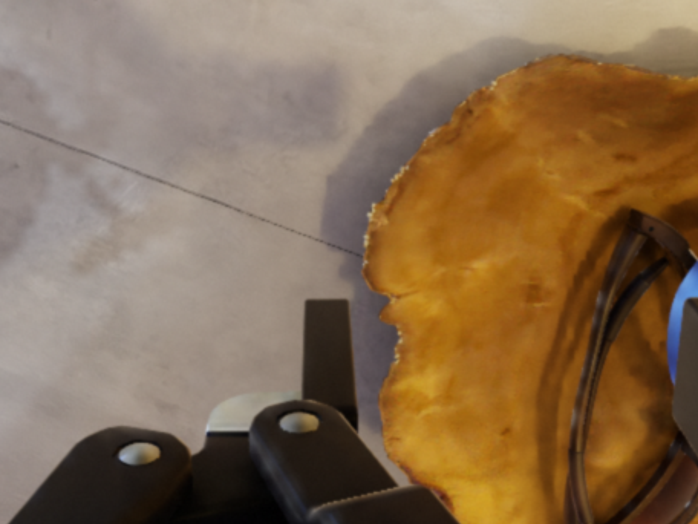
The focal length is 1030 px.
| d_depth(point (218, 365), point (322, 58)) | 66 mm |
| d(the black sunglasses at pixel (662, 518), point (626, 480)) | 29 mm |
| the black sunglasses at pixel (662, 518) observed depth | 395 mm |
